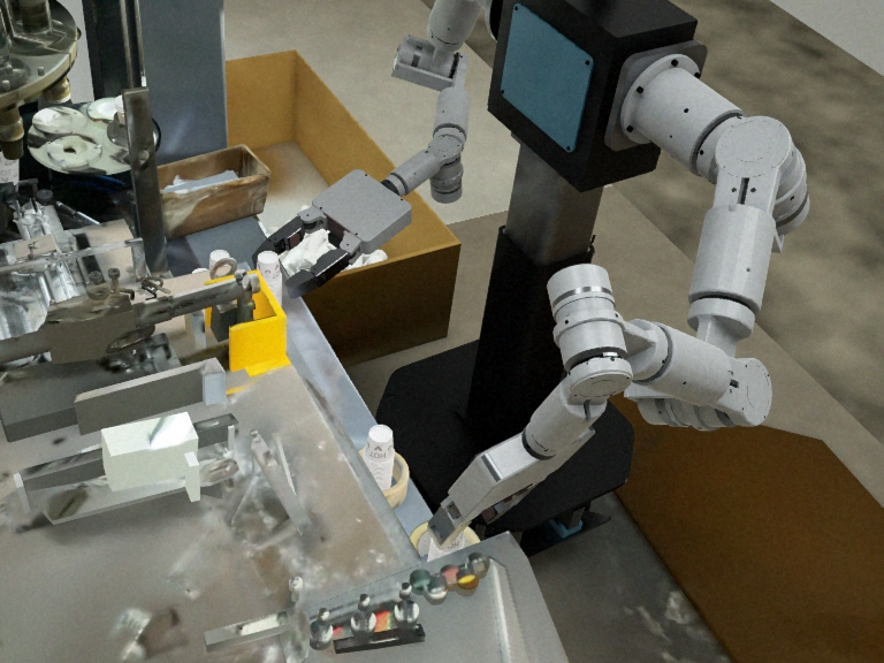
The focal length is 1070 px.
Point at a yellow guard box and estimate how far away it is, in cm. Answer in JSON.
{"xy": [258, 350], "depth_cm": 158.1}
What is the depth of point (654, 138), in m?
1.626
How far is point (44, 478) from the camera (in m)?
1.325
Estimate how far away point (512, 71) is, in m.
1.828
